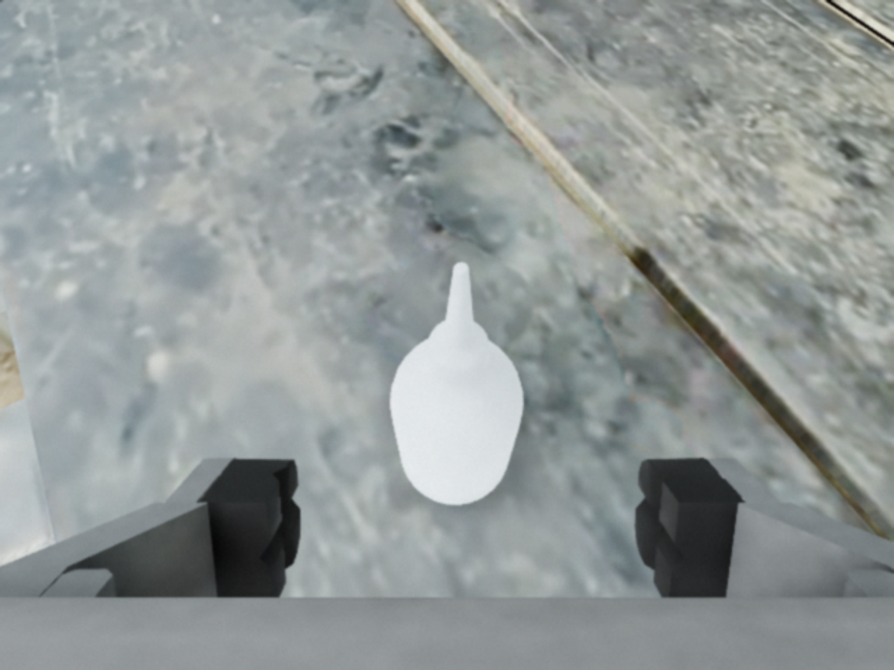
gripper-frame offset to the spot at pixel (450, 436): Left: 3mm, up: 1mm, forward: 21mm.
lateral and vertical gripper move to the spot at pixel (430, 426): Left: 7mm, up: 3mm.
side offset from the gripper to the small white squeeze bottle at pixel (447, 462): Left: 3mm.
